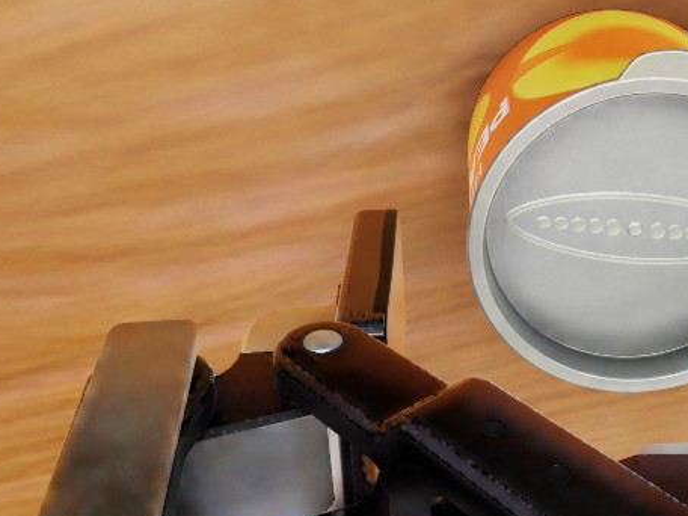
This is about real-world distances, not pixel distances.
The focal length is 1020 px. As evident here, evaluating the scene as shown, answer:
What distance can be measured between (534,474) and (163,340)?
4.8cm

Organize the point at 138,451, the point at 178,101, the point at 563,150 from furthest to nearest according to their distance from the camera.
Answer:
the point at 178,101 → the point at 563,150 → the point at 138,451

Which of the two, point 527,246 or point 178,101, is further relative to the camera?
point 178,101

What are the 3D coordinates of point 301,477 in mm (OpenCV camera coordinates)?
(-5, 26, 121)

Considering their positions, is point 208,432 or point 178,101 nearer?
point 208,432

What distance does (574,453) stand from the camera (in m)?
0.092

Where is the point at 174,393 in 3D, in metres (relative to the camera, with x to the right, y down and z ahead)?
(-0.018, 0.014, 0.108)

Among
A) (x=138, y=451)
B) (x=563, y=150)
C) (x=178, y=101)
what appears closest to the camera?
(x=138, y=451)

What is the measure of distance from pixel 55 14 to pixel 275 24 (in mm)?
50

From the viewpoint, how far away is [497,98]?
211 millimetres

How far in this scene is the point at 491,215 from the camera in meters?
0.195

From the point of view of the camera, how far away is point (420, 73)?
23.5cm

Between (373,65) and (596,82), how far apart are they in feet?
0.230

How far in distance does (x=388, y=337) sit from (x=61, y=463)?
47mm

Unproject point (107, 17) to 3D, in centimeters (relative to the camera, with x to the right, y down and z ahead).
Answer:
(-5.4, -5.5, 23.7)

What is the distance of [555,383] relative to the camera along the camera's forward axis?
0.269 m

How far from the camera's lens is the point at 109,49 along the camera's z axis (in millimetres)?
240

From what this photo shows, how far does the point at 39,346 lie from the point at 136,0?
99 millimetres

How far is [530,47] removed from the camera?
218mm

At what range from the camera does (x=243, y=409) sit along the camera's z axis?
0.391ft

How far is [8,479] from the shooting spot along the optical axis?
30.0 cm

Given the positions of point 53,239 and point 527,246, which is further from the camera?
point 53,239

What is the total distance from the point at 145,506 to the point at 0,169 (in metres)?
0.183
